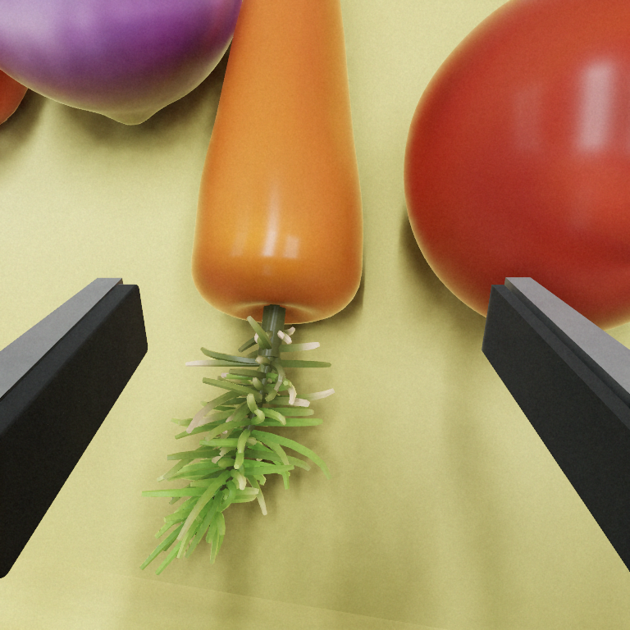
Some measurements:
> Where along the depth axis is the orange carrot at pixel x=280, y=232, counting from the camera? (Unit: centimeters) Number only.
11.5
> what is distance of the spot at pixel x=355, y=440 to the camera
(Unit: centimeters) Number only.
14.9
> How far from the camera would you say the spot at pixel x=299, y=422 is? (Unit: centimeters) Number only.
12.8
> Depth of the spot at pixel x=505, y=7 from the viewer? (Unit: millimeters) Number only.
97
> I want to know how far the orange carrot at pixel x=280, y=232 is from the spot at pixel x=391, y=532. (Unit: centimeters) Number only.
9.1
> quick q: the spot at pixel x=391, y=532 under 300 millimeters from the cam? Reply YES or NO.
YES
